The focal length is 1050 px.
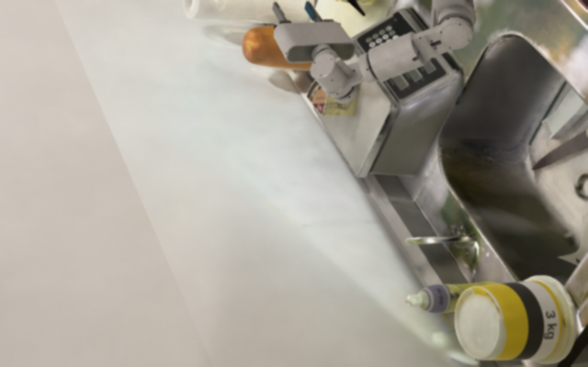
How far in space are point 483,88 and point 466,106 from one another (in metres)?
0.061

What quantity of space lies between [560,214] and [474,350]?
52.6 cm

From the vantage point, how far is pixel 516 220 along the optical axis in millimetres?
2488

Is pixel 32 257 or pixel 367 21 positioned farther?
pixel 367 21

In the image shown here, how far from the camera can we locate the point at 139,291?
2136mm

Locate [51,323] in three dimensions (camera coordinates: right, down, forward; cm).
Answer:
(-45.9, 26.6, 199.8)

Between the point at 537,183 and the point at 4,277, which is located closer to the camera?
the point at 4,277

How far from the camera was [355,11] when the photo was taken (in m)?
2.833

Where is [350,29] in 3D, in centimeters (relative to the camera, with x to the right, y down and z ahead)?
(15.3, -41.7, 285.5)

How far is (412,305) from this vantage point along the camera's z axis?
2.265m

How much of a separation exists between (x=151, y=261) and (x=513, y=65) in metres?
0.959

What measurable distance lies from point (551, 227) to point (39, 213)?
1180mm

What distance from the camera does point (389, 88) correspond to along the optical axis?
8.206 feet

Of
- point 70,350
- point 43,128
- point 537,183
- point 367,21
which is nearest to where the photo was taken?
point 70,350

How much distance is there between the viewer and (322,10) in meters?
2.979

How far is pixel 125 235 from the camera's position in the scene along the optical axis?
7.376ft

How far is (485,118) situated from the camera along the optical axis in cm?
256.5
